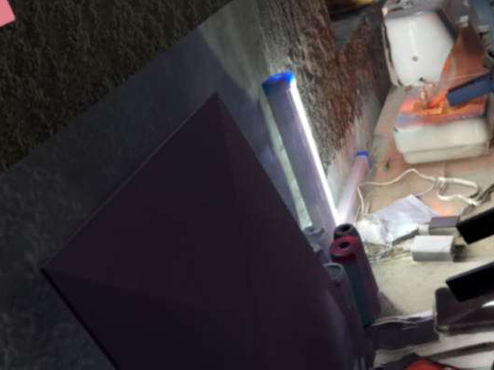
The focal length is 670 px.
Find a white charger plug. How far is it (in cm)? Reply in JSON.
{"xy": [424, 249], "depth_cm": 98.7}
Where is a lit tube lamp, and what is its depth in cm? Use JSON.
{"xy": [296, 131], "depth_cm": 94.4}
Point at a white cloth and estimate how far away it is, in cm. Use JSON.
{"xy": [388, 218], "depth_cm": 113.5}
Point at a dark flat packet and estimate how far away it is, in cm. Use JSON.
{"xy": [389, 331], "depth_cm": 87.7}
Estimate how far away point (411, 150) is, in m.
1.270
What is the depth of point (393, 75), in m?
1.263
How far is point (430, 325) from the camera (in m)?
0.864
